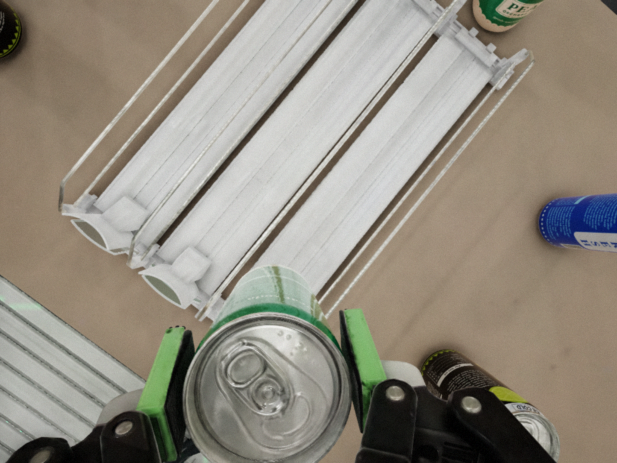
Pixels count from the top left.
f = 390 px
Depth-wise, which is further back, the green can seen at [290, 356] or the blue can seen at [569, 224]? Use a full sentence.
For the green can seen at [290, 356] versus the blue can seen at [569, 224], the deeper object is the blue can.

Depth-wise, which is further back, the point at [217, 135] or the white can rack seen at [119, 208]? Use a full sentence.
For the point at [217, 135] versus the white can rack seen at [119, 208], the deeper object is the white can rack seen at [119, 208].

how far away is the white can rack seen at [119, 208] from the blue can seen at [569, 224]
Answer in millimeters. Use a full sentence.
Measured point to point, the blue can seen at [569, 224] and the white can rack seen at [119, 208] are 411mm apart.

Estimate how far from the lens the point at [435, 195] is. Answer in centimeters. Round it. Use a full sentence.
Seen from the camera, the point at [435, 195] lies at a depth of 40cm.

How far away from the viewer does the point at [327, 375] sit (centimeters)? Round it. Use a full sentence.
The distance from the camera to the point at [327, 375] is 12cm.

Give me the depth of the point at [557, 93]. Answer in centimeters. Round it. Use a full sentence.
The point at [557, 93] has a depth from the camera of 41cm.

